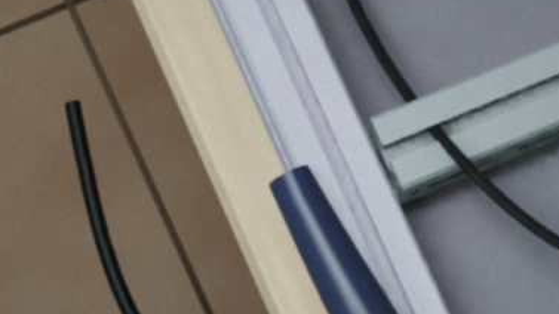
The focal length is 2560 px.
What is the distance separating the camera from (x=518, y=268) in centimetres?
129.7

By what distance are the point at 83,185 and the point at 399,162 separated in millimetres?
157

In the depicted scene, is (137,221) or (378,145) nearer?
(378,145)

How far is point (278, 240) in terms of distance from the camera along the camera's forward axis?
130.2cm

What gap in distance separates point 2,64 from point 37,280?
19.3 cm

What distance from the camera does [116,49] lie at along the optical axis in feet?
7.238

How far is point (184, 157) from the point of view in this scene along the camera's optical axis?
7.171 ft

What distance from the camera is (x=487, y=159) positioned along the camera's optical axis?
4.203ft

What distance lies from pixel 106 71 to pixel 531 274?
37.59 inches

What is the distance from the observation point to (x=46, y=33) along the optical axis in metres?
2.206

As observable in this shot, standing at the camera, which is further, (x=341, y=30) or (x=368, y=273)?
(x=341, y=30)

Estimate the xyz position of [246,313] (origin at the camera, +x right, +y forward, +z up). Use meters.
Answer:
(-0.027, 2.155, -0.132)

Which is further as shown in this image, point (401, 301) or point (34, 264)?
point (34, 264)

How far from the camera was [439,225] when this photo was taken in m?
1.300

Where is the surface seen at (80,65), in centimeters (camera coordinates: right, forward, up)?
(-17.1, 220.1, 7.9)

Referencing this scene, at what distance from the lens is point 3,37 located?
86.72 inches

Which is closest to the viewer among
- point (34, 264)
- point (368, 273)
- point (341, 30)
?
point (368, 273)

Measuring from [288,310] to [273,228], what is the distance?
4.3 centimetres

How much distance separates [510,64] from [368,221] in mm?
107

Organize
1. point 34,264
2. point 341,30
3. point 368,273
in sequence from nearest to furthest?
point 368,273, point 341,30, point 34,264

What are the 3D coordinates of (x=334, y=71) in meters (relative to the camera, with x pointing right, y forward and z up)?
(0.027, 1.275, 0.043)

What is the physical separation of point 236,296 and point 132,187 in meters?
0.129

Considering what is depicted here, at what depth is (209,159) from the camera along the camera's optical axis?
1.319m
